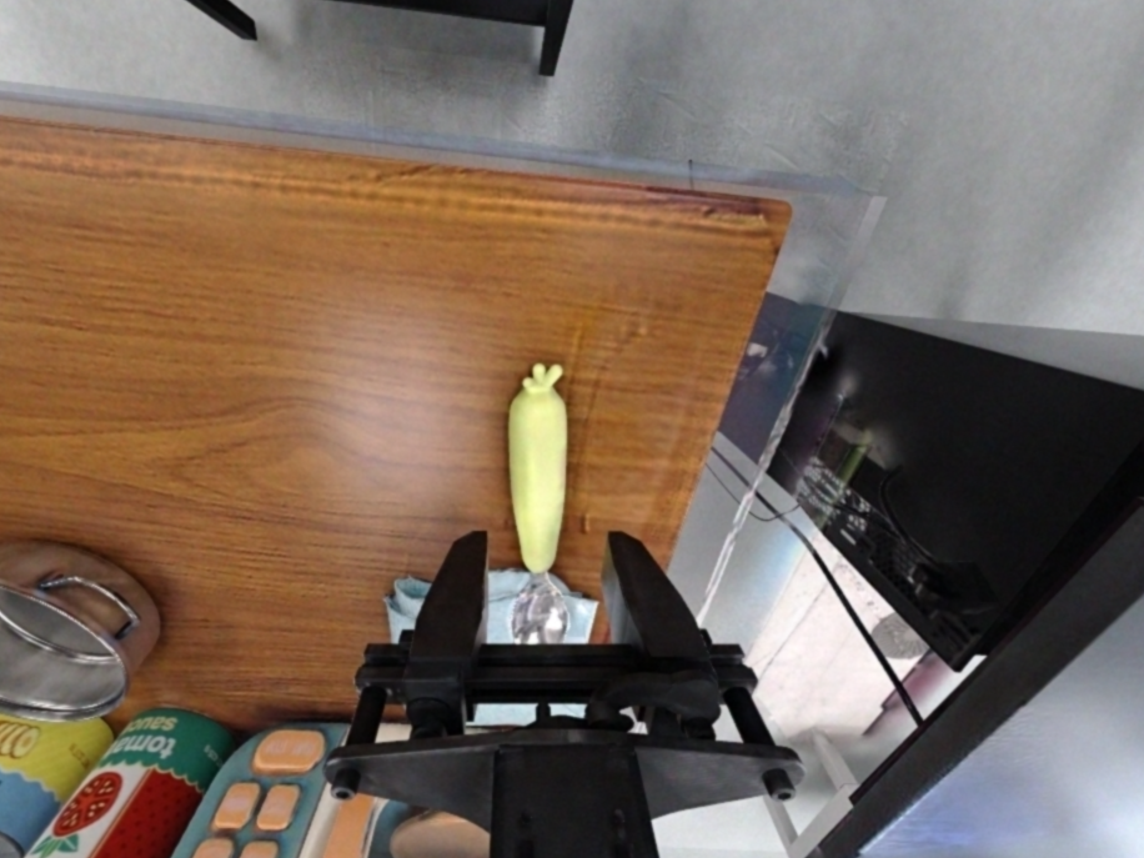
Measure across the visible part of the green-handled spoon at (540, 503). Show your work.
Actual size ≈ 2.1 cm
Opposite edges: (513, 503), (562, 503)
Size in pixels = 562 - 513 = 49 px
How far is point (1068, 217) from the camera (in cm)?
74.3
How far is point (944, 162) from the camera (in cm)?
70.5
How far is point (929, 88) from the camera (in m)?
0.659
